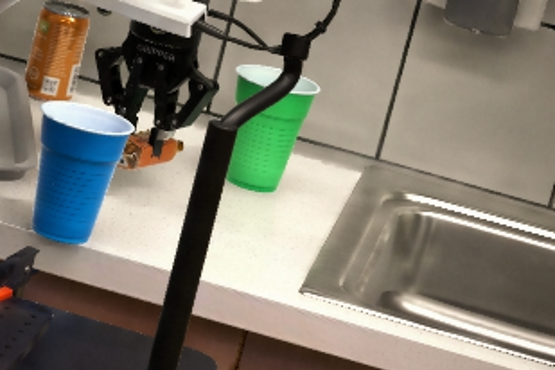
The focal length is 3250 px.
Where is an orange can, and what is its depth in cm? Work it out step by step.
Position in the image: (63, 47)
Opposite edges: (30, 46), (80, 58)
Size in the image = sqrt((80 - 30)^2 + (58 - 46)^2) = 51 px
Physical size: about 5.7 cm
Depth = focal length * physical size / size in the image = 3250 * 5.7 / 51 = 363.2 cm
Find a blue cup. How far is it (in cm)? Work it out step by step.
Position in the image: (78, 148)
Opposite edges: (47, 238), (91, 106)
Size in the image = sqrt((91 - 47)^2 + (238 - 106)^2) = 139 px
Physical size: about 14.1 cm
Depth = focal length * physical size / size in the image = 3250 * 14.1 / 139 = 329.7 cm
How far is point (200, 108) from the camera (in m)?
3.313
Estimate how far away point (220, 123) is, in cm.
263.9
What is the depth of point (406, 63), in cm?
366.8
